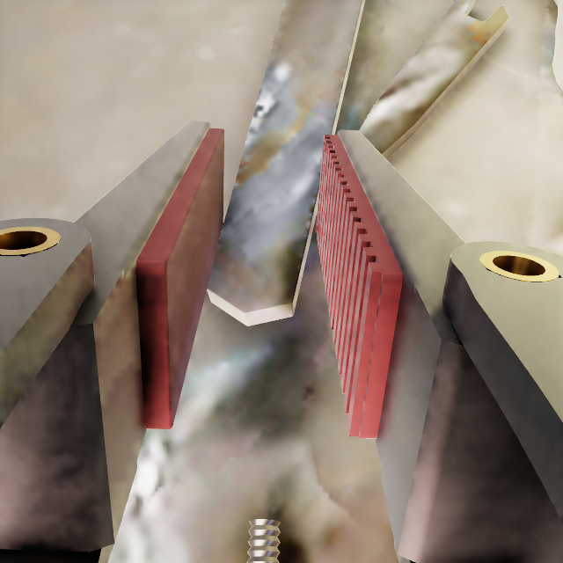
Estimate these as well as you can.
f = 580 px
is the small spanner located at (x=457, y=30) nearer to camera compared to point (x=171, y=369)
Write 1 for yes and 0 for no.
0
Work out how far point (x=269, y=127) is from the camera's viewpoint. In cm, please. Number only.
13.5
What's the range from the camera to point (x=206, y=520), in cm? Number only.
11.2
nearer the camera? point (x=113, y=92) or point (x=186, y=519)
point (x=186, y=519)
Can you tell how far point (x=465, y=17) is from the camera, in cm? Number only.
16.3
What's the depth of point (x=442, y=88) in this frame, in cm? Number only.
15.1
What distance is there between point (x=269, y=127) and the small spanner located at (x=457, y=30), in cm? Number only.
6.8
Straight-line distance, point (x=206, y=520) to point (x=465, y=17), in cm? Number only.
14.8
